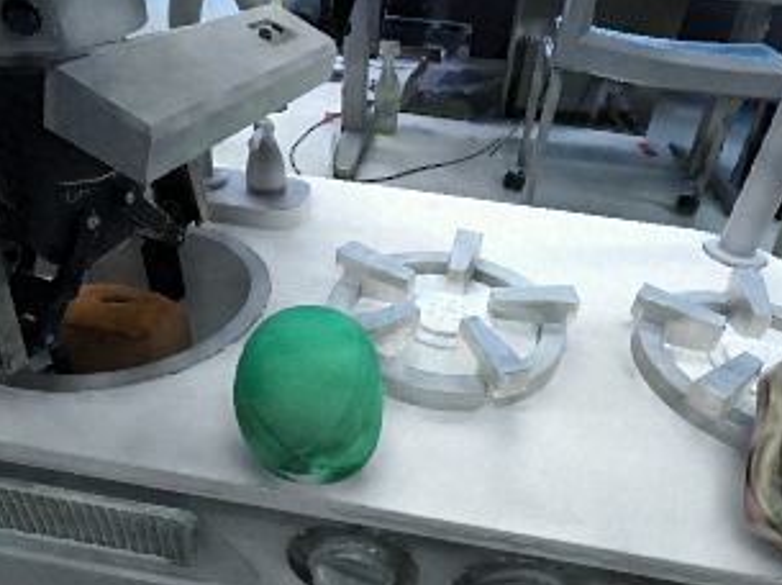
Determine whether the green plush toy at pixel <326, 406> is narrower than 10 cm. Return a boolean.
true
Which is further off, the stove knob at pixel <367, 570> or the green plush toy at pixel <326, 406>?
the stove knob
